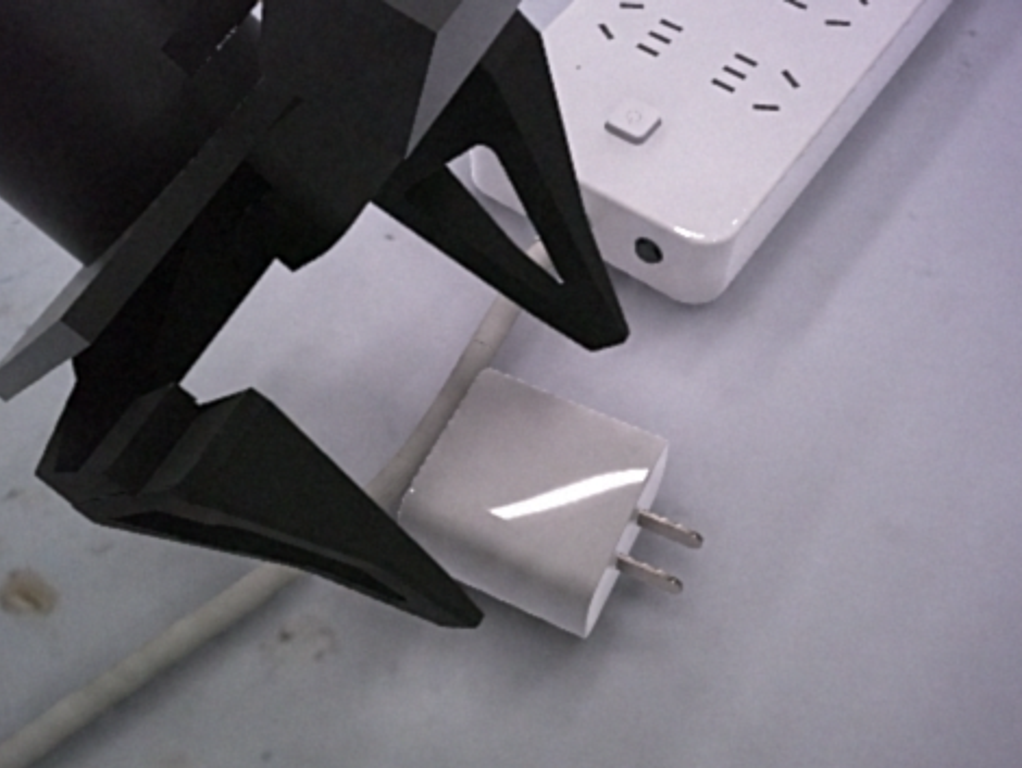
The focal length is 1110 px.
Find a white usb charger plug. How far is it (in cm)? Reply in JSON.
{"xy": [583, 494], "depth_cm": 25.0}
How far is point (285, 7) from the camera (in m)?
0.13
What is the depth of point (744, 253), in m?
0.31
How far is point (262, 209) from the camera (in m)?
0.19
